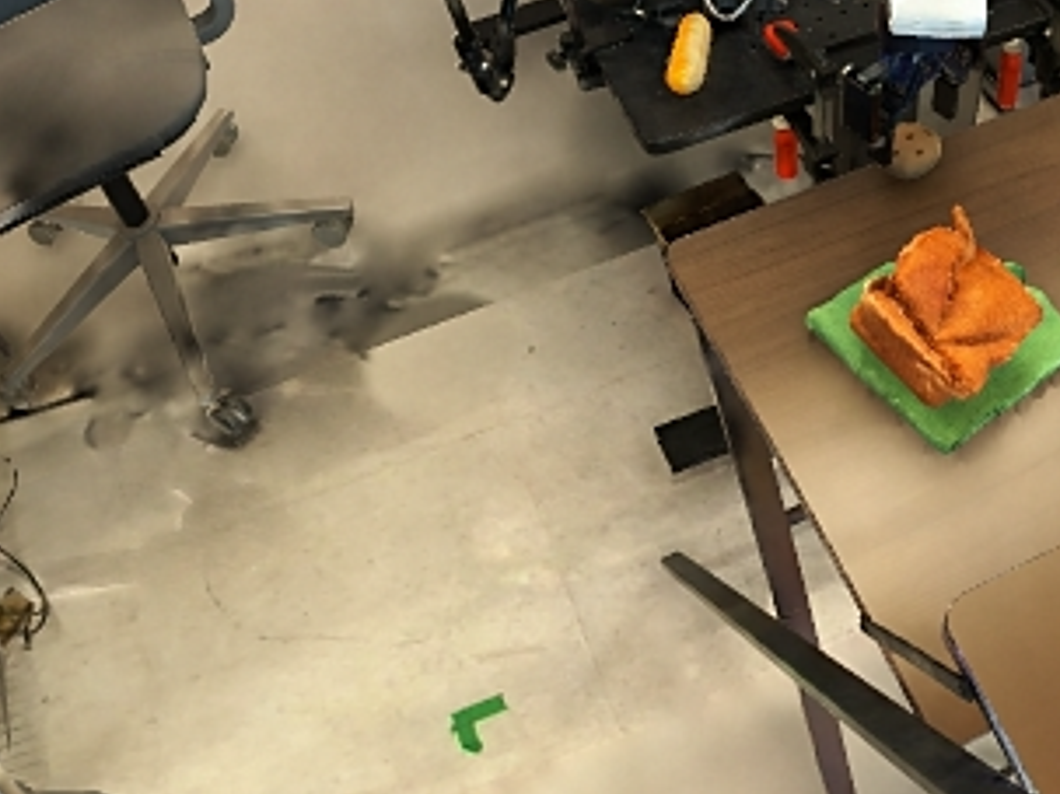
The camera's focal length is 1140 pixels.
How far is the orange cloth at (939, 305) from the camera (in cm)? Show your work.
True size ≈ 10.0 cm
Endpoints: (896, 258), (996, 367)
Size in pixels = sqrt((996 - 896)^2 + (367 - 258)^2) = 148 px
Depth = focal length * true size / size in pixels = 1140 * 10.0 / 148 = 77.0 cm
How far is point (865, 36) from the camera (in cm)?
99.0
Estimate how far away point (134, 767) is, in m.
1.449
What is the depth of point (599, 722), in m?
1.398
